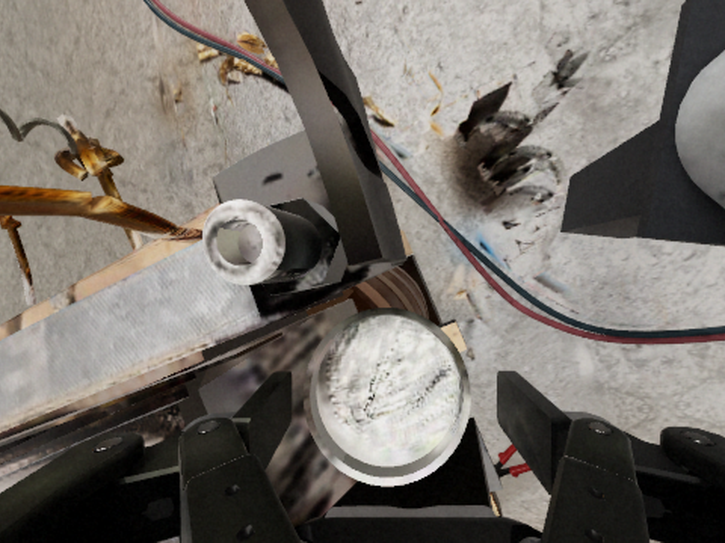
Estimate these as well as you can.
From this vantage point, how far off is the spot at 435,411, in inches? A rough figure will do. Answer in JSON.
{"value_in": 5}
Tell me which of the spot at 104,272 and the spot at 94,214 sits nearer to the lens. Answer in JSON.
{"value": "spot at 94,214"}
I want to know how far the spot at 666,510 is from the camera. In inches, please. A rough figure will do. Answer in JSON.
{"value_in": 2}
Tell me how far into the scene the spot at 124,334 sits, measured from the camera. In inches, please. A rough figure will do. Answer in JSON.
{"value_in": 5}
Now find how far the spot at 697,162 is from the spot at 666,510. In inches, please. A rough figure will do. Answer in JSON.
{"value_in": 11}
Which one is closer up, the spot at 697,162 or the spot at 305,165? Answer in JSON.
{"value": "spot at 305,165"}
